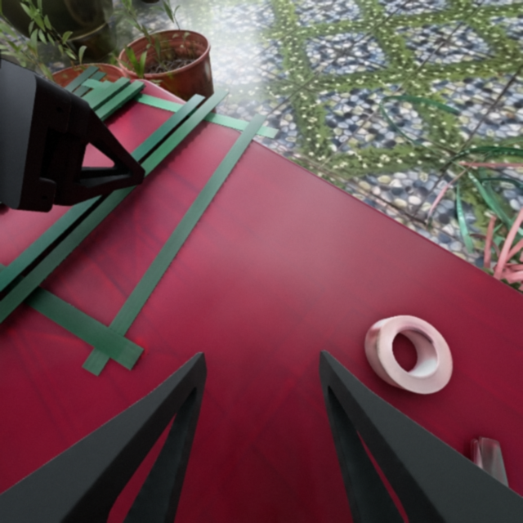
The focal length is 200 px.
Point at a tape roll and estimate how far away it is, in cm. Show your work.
Pixel: (377, 341)
Edge pixels: (397, 387), (420, 318)
Apparent span = sqrt((420 - 397)^2 + (387 - 318)^2) = 73 px
True span ≈ 4.5 cm
Depth = focal length * true span / apparent span = 200 * 4.5 / 73 = 12.3 cm
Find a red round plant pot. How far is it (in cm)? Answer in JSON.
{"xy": [112, 74], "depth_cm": 77.5}
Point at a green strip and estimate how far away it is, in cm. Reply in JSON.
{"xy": [86, 228], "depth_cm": 18.4}
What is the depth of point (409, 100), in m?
0.97
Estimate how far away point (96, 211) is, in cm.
19.1
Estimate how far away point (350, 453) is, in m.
0.07
